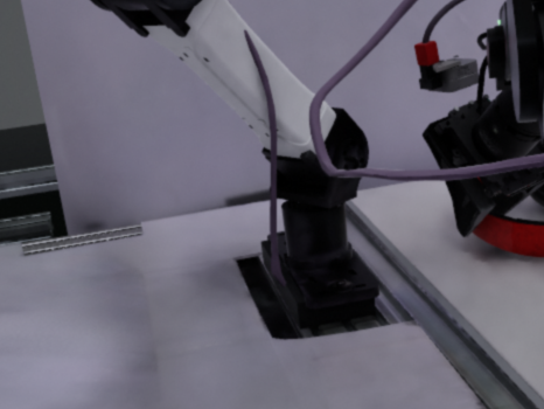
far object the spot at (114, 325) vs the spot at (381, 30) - The spot at (114, 325).
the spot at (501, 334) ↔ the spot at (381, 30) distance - 32.2 centimeters.
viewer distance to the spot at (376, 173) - 41.1 centimeters.
